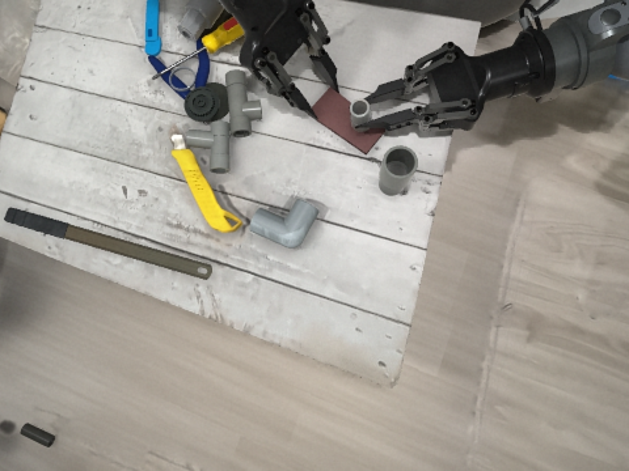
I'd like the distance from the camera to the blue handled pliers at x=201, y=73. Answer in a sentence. The depth of the blue handled pliers at x=201, y=73 is 60.0 cm.
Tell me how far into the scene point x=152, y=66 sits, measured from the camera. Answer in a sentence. The range from the camera to point x=152, y=66 is 61.4 cm.
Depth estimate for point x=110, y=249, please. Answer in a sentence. From the lens, point x=110, y=249 is about 57.9 cm away.
